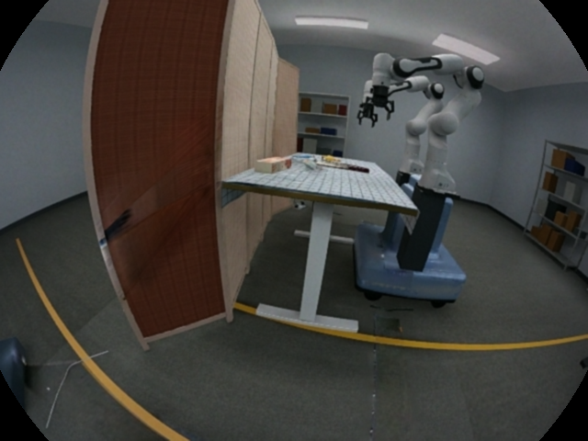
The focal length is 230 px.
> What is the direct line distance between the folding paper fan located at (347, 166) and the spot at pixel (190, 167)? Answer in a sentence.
distance from the folding paper fan located at (347, 166) to the spot at pixel (190, 167) is roughly 35.9 inches
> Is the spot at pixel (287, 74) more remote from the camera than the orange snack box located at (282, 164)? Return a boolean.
true
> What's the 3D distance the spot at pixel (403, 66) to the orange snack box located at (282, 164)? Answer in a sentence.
The 3D distance between the spot at pixel (403, 66) and the orange snack box located at (282, 164) comes to 28.5 inches.
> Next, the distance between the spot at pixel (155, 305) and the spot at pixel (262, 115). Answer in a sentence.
The spot at pixel (155, 305) and the spot at pixel (262, 115) sit about 52.0 inches from each other.
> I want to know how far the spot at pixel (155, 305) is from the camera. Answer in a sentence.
The depth at the spot at pixel (155, 305) is 31.5 inches.
